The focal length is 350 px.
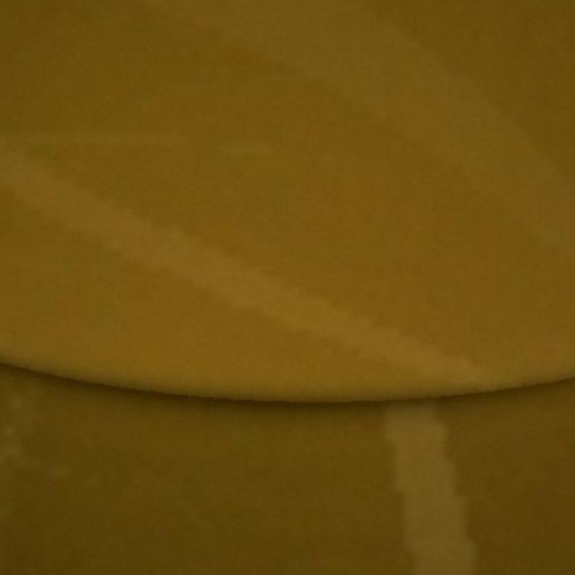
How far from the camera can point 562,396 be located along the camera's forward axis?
0.136 metres

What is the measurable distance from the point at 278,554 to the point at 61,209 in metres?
0.112

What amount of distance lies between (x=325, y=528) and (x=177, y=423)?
0.061m

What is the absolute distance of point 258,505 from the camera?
0.325 ft

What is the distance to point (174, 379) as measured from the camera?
11.6 centimetres

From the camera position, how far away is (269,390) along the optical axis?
122mm

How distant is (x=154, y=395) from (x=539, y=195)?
0.454ft

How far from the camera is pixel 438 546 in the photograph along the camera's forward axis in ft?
0.295

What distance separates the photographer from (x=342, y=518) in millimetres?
98

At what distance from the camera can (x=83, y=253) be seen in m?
0.078

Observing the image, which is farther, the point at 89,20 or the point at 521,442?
the point at 521,442

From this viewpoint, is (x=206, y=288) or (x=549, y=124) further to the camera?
(x=206, y=288)

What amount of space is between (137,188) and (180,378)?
0.071m

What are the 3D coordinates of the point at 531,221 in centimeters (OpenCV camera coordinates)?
(6.2, -1.6, 7.4)

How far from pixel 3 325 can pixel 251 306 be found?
9.4 centimetres

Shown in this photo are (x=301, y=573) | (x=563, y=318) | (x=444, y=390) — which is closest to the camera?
(x=301, y=573)

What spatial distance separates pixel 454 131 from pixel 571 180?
39 millimetres

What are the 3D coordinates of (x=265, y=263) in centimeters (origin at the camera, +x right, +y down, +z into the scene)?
(-0.5, -0.6, 8.2)

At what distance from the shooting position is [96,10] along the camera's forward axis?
4.1 cm

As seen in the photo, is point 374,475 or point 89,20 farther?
point 374,475

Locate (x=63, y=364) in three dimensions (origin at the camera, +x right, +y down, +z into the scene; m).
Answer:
(-0.084, 0.030, 0.112)

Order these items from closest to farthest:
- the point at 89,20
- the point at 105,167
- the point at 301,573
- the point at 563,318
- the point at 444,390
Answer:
1. the point at 89,20
2. the point at 105,167
3. the point at 301,573
4. the point at 563,318
5. the point at 444,390

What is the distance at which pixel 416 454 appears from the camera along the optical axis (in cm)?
11.6
